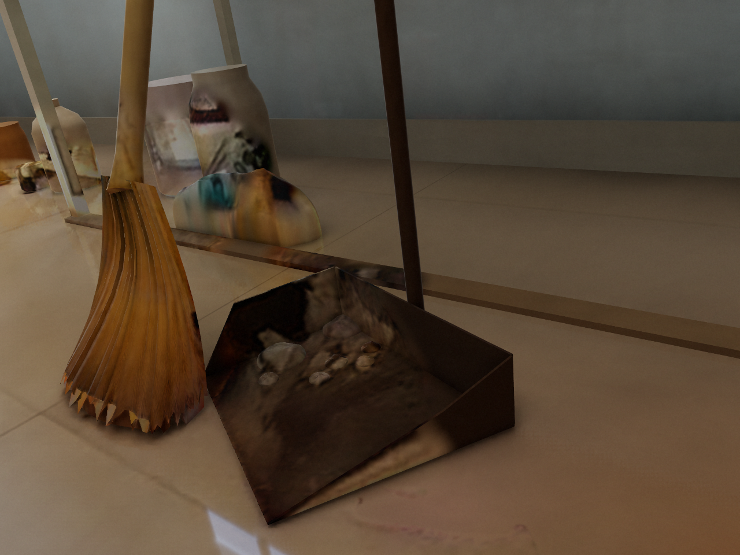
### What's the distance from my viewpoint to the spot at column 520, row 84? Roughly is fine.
Approximately 129 cm.

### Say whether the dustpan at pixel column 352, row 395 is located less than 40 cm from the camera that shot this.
No

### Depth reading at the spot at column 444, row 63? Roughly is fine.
It's 137 cm away.

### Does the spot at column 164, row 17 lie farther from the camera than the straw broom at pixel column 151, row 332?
Yes

